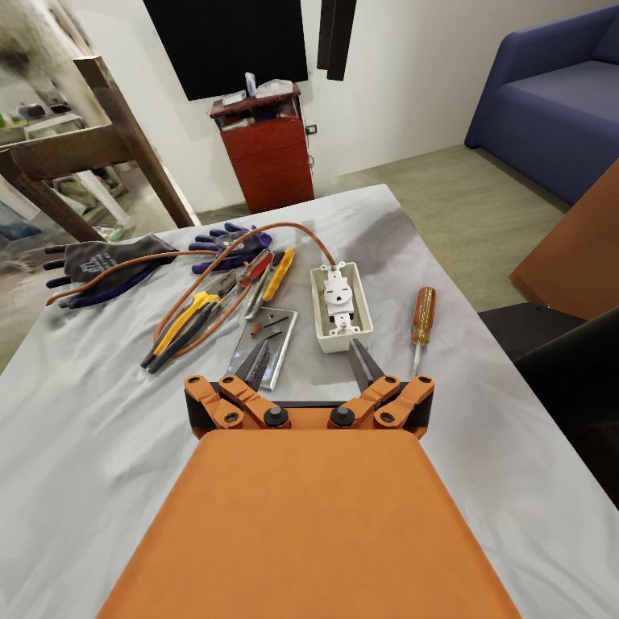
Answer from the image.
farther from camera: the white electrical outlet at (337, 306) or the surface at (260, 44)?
the surface at (260, 44)
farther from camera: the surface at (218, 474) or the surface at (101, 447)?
the surface at (101, 447)
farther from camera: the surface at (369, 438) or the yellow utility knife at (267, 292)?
the yellow utility knife at (267, 292)
